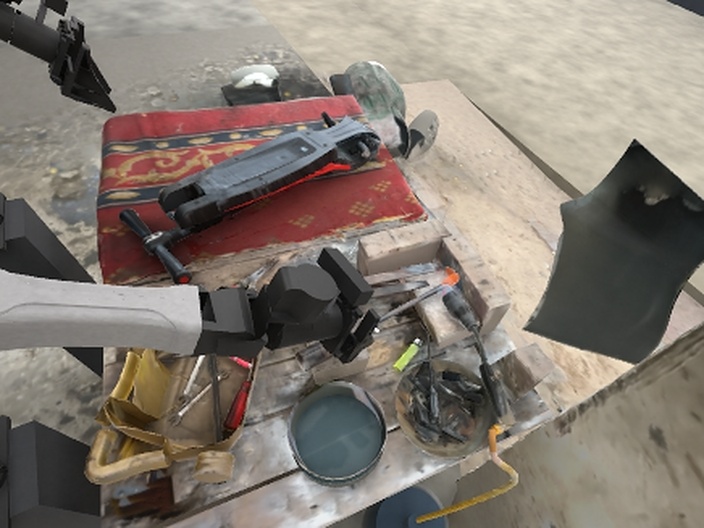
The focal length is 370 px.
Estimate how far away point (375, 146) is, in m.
1.044
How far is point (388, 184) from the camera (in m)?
1.036
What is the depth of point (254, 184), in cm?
84.6
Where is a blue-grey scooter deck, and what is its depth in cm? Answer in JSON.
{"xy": [217, 202], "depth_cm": 80.4}
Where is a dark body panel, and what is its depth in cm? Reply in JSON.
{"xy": [648, 246], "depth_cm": 63.8}
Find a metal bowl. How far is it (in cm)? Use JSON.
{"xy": [486, 419], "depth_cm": 64.9}
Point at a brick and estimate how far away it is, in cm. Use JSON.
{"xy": [486, 310], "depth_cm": 71.3}
